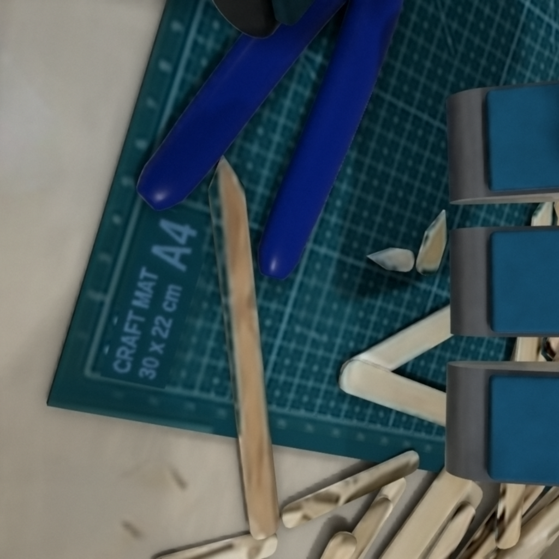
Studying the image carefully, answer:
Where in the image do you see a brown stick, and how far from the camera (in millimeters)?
(241, 360), 162 millimeters

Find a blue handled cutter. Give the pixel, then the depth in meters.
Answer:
(299,177), 0.154 meters

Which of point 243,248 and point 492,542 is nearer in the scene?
point 243,248

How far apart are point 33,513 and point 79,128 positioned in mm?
99

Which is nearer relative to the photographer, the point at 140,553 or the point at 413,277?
the point at 140,553

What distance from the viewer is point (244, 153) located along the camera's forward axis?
0.155 metres

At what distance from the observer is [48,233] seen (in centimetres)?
13.9

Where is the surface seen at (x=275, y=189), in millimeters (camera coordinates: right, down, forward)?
(-1, -25, 160)

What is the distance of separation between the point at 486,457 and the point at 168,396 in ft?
0.268

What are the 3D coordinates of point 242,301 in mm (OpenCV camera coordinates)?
(-10, 6, 159)

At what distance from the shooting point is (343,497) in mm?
189

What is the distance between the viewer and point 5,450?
5.60 inches

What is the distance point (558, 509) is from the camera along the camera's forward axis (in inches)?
9.14

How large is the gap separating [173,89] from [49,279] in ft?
0.185

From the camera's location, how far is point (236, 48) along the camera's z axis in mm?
142

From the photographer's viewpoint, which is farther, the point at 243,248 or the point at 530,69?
the point at 530,69

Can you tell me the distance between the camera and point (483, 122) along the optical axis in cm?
12.7

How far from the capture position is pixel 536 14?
193 mm

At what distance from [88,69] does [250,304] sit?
0.238 ft
